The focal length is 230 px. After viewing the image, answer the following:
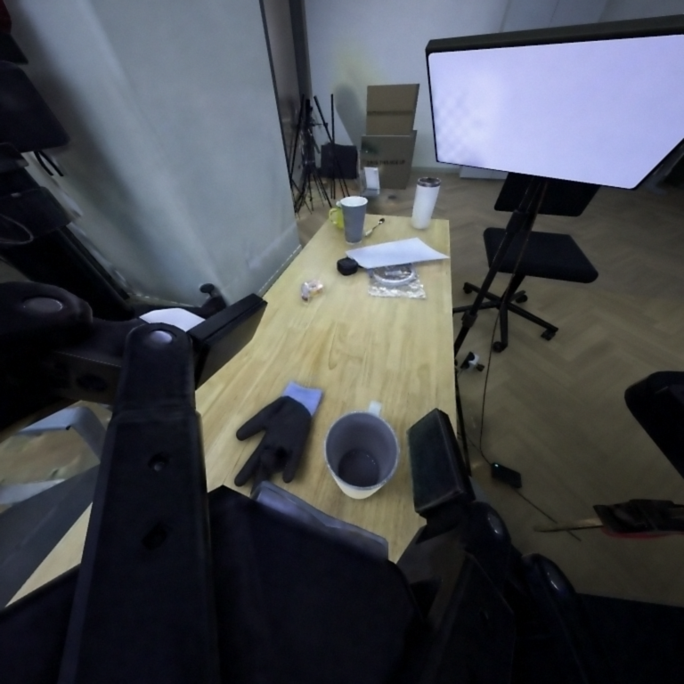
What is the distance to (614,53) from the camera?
0.833ft

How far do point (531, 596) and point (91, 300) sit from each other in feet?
5.226

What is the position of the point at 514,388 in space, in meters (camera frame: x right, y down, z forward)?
(0.899, 0.244, 1.189)

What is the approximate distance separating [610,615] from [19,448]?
209.6 centimetres

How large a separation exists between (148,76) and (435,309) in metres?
1.328

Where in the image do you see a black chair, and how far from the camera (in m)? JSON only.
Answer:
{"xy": [541, 256], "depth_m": 1.131}

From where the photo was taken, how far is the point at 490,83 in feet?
1.097

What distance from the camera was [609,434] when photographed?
1026 millimetres

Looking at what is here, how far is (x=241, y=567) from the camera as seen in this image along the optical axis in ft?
0.109

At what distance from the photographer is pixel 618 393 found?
1157 mm

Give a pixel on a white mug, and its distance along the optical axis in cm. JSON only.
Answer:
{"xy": [358, 475], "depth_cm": 34.1}

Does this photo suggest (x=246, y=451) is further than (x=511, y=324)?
No

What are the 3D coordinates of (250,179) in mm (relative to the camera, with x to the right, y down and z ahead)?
(-572, -1018, 1429)

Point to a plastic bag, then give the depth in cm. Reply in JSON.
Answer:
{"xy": [383, 284], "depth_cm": 66.1}

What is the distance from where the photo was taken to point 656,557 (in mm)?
761

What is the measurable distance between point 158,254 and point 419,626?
1.804 m

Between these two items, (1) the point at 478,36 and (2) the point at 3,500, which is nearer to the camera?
(1) the point at 478,36

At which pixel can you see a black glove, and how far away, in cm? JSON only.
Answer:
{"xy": [280, 443], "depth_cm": 37.1}

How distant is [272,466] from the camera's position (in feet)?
1.118

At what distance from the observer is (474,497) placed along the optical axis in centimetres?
7.2

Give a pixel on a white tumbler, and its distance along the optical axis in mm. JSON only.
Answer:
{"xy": [428, 202], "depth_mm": 843}

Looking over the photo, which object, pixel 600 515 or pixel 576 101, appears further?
pixel 576 101
